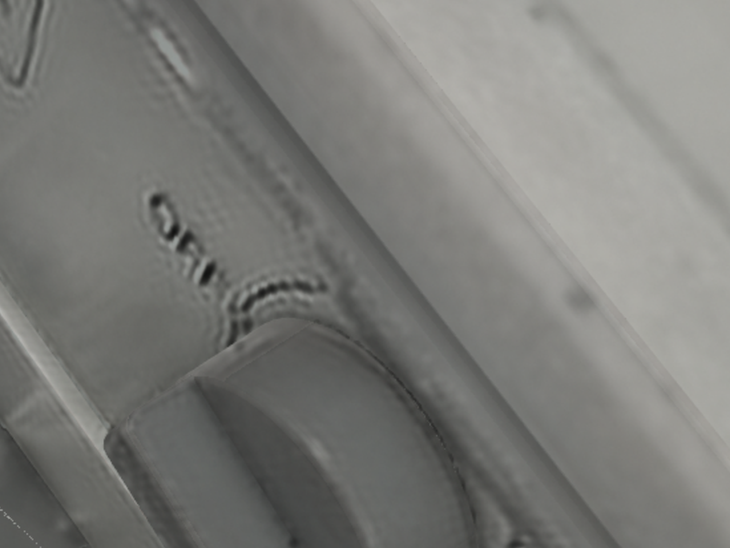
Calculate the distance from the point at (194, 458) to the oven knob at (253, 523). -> about 1.0cm
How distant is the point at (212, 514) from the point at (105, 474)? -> about 7.3cm
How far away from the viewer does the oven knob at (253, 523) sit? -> about 13.9cm
